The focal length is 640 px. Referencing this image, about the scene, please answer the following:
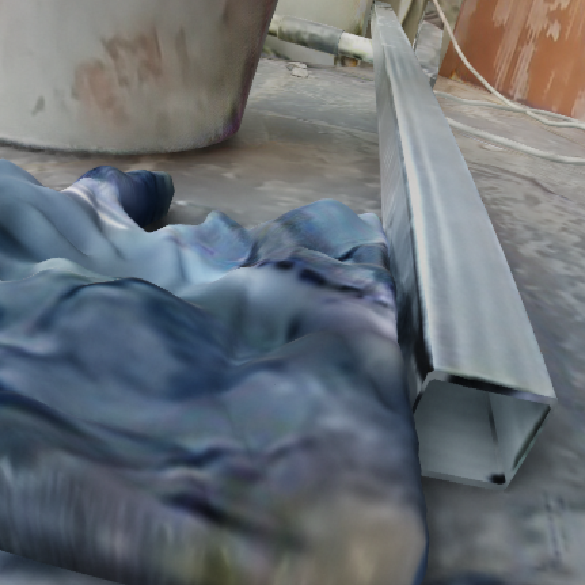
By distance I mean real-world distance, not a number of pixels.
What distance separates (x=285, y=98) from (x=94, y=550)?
509mm

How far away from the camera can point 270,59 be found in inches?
32.44

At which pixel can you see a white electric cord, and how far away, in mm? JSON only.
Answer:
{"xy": [578, 160], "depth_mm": 519}

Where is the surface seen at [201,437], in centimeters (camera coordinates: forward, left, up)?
(11.0, 1.6, -2.6)

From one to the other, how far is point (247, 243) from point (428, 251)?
0.185ft

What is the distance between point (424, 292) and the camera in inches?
6.02

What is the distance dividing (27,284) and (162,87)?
0.196m

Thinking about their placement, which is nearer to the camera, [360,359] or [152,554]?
[152,554]

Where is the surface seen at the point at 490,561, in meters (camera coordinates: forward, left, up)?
(0.121, -0.041, -0.056)

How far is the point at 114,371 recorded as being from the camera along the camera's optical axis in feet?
0.406

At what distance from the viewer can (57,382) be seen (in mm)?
114

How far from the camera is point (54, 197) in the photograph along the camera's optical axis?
0.183 meters

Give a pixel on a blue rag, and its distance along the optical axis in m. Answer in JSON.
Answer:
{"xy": [72, 439], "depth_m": 0.097}

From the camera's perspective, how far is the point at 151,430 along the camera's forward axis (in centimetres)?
11.4

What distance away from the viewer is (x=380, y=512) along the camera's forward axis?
100 millimetres

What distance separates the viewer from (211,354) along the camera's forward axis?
0.454 ft

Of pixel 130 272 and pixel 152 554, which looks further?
pixel 130 272

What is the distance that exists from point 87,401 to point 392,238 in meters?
0.131
